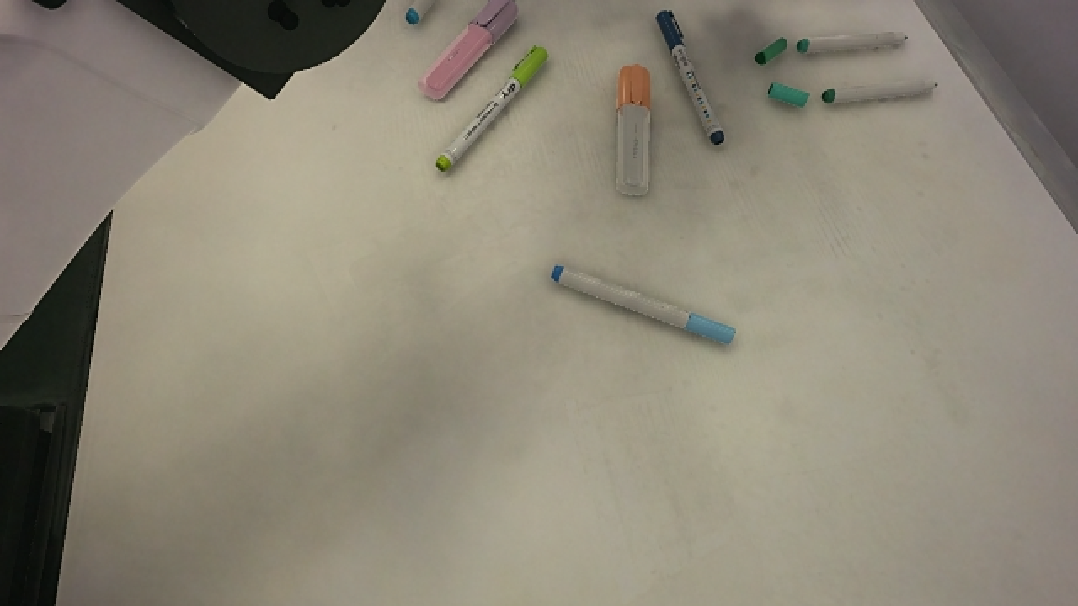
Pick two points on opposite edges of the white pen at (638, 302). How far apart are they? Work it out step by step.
Real size: about 9.3 cm
Edge pixels: (552, 271), (686, 320)
Apparent size = sqrt((686 - 552)^2 + (320 - 271)^2) = 143 px
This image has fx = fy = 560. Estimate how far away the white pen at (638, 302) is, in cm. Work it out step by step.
Depth = focal length * real size / apparent size = 560 * 9.3 / 143 = 36.4 cm
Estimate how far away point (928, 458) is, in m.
0.349
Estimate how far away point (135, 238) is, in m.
0.366
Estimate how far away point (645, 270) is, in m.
0.390
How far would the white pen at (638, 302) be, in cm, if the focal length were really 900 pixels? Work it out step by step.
Depth = focal length * real size / apparent size = 900 * 9.3 / 143 = 58.5 cm
